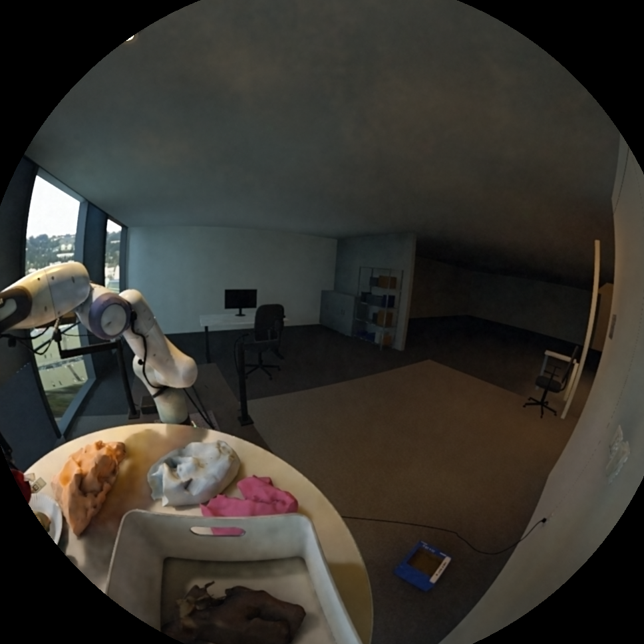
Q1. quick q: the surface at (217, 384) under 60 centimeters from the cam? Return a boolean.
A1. false

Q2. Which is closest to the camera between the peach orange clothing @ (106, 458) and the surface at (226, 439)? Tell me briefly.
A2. Going with the peach orange clothing @ (106, 458).

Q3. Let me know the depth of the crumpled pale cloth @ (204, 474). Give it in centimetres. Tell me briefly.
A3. Estimated at 42.7 centimeters.

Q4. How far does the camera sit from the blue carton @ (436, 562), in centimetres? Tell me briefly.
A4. Around 82.9 centimeters.

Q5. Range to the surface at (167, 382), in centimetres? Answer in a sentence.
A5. It's roughly 62.9 centimeters from the lens.

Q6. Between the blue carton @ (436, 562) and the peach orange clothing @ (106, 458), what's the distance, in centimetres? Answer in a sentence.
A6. I get 175.9 centimeters.

